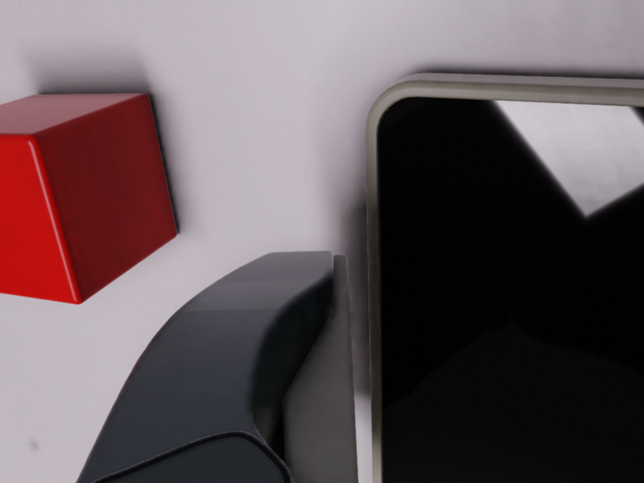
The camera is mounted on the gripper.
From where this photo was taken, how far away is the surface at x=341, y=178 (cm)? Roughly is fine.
The surface at x=341, y=178 sits about 16 centimeters away.

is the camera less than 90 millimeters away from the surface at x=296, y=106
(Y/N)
N

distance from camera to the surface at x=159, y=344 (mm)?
Looks like 90 millimeters.

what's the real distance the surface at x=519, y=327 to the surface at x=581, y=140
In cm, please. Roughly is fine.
It's about 4 centimeters.

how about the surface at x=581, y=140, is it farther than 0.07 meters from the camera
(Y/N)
Y

